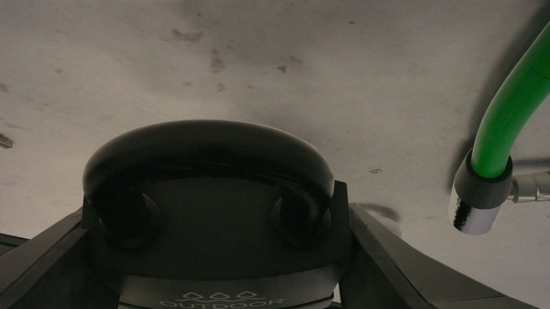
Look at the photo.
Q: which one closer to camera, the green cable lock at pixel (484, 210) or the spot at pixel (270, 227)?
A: The spot at pixel (270, 227)
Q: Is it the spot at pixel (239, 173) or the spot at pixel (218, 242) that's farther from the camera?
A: The spot at pixel (218, 242)
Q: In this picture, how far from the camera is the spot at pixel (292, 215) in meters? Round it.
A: About 0.11 m
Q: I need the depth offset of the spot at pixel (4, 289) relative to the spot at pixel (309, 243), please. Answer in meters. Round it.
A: About -0.03 m
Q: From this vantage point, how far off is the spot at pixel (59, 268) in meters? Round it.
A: About 0.11 m
